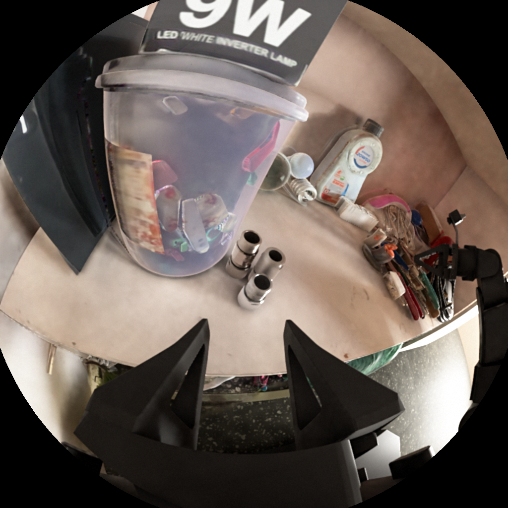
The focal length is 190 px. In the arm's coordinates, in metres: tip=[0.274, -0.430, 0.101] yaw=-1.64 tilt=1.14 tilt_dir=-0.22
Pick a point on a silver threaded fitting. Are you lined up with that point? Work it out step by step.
Silver threaded fitting: at (249, 250)
Where the gripper would land, going straight down: (222, 349)
Offset right in the picture ≈ 0.010 m
Offset up in the picture ≈ 0.085 m
Picture right, in the arm's axes = (cos(yaw), sin(yaw)) = (cos(-1.64), sin(-1.64)) = (-0.069, -0.998)
Picture up, in the arm's axes = (-sin(yaw), cos(yaw)) = (0.998, -0.069)
Move = offset right × picture right + offset up × picture up = 0.010 × (-0.069, -0.998) + 0.085 × (0.998, -0.069) = (0.084, -0.016) m
Target = tip + move = (0.274, -0.430) + (0.084, -0.016) = (0.358, -0.446) m
Length of the move = √(0.084² + (-0.016)²) = 0.086 m
Lined up (within 0.02 m)? 0.086 ≥ 0.02, so no
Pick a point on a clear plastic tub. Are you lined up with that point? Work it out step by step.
Clear plastic tub: at (207, 150)
Where the gripper would land, going straight down: (222, 349)
Offset right in the picture ≈ -0.045 m
Offset up in the picture ≈ 0.063 m
Picture right, in the arm's axes = (cos(yaw), sin(yaw)) = (cos(-1.64), sin(-1.64)) = (-0.069, -0.998)
Picture up, in the arm's axes = (-sin(yaw), cos(yaw)) = (0.998, -0.069)
Move = offset right × picture right + offset up × picture up = -0.045 × (-0.069, -0.998) + 0.063 × (0.998, -0.069) = (0.066, 0.041) m
Target = tip + move = (0.274, -0.430) + (0.066, 0.041) = (0.340, -0.389) m
Length of the move = √(0.066² + 0.041²) = 0.078 m
Lined up (within 0.02 m)? 0.078 ≥ 0.02, so no
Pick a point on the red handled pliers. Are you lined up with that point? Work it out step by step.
Red handled pliers: at (413, 307)
Where the gripper would land, going straight down: (222, 349)
Offset right in the picture ≈ 0.400 m
Offset up in the picture ≈ 0.063 m
Picture right, in the arm's axes = (cos(yaw), sin(yaw)) = (cos(-1.64), sin(-1.64)) = (-0.069, -0.998)
Picture up, in the arm's axes = (-sin(yaw), cos(yaw)) = (0.998, -0.069)
Move = offset right × picture right + offset up × picture up = 0.400 × (-0.069, -0.998) + 0.063 × (0.998, -0.069) = (0.035, -0.404) m
Target = tip + move = (0.274, -0.430) + (0.035, -0.404) = (0.309, -0.834) m
Length of the move = √(0.035² + (-0.404)²) = 0.406 m
Lined up (within 0.02 m)? 0.406 ≥ 0.02, so no
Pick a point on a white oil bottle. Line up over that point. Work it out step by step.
White oil bottle: at (345, 168)
Where the gripper would land, going straight down: (222, 349)
Offset right in the picture ≈ 0.220 m
Offset up in the picture ≈ 0.351 m
Picture right, in the arm's axes = (cos(yaw), sin(yaw)) = (cos(-1.64), sin(-1.64)) = (-0.069, -0.998)
Picture up, in the arm's axes = (-sin(yaw), cos(yaw)) = (0.998, -0.069)
Move = offset right × picture right + offset up × picture up = 0.220 × (-0.069, -0.998) + 0.351 × (0.998, -0.069) = (0.335, -0.244) m
Target = tip + move = (0.274, -0.430) + (0.335, -0.244) = (0.609, -0.674) m
Length of the move = √(0.335² + (-0.244)²) = 0.414 m
Lined up to begin with (within 0.02 m)? 0.414 ≥ 0.02, so no
